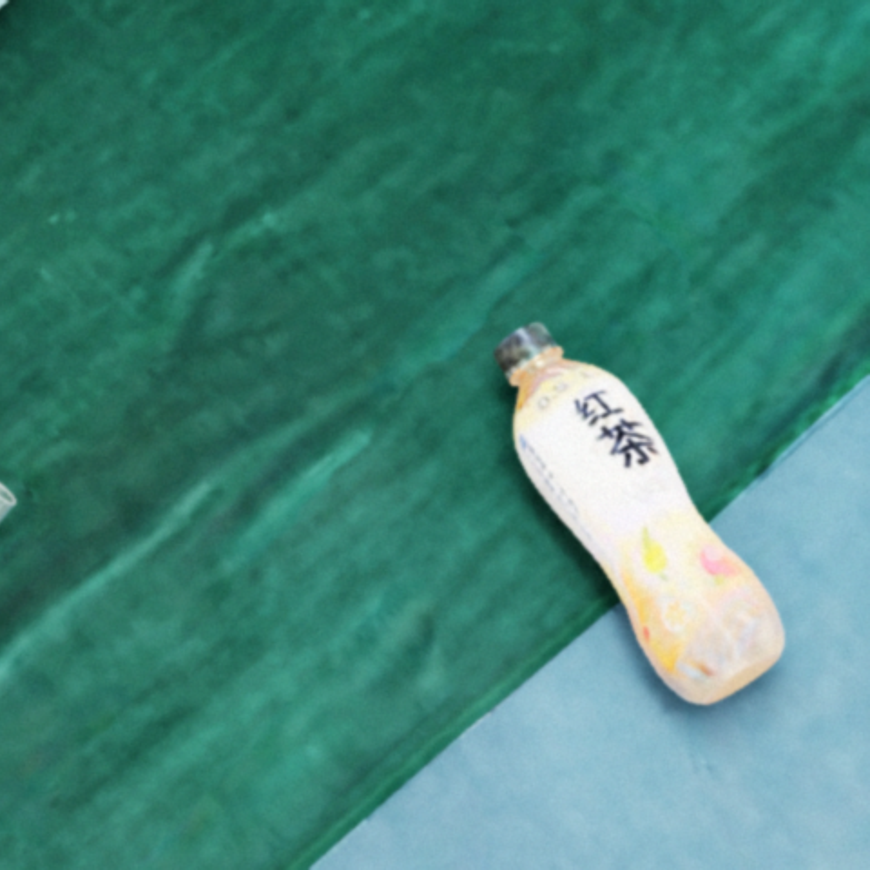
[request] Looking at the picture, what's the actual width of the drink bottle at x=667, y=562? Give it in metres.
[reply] 0.06 meters
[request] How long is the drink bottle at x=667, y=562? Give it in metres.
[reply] 0.19 meters
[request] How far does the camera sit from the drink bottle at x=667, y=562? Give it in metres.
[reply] 2.31 meters
